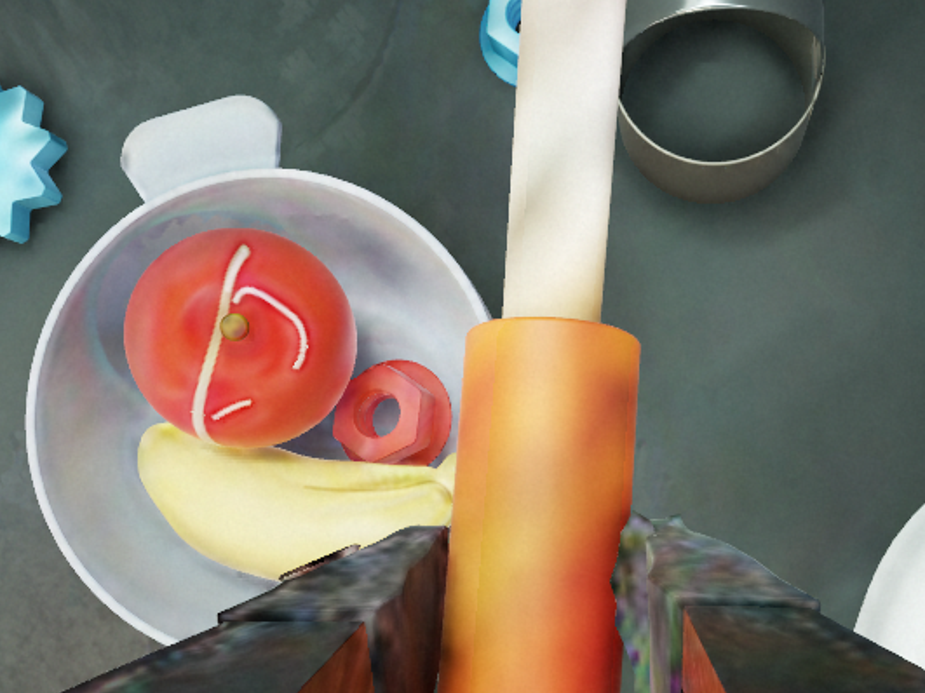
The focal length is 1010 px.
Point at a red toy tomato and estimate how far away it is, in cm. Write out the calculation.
Position in the image: (218, 300)
Edges: (123, 338), (356, 338)
Span in pixels = 356 - 123 = 233 px
Real span: about 5.5 cm
Depth = focal length * real span / span in pixels = 1010 * 5.5 / 233 = 23.8 cm
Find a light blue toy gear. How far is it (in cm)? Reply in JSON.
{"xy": [18, 124], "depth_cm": 29.8}
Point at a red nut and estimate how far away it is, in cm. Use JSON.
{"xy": [415, 380], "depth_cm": 28.7}
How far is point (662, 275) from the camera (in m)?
0.29
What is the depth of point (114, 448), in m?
0.28
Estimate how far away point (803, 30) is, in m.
0.27
